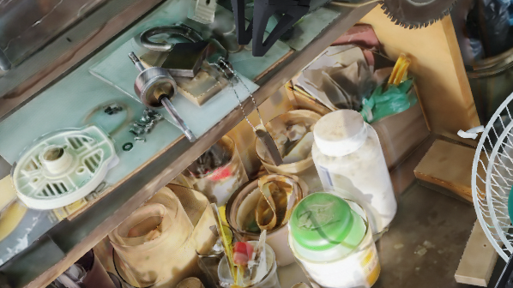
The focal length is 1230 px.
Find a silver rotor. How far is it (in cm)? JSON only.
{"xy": [162, 90], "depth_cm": 139.5}
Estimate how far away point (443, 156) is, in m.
1.691
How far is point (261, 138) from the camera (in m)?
1.412
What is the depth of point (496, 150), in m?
1.558
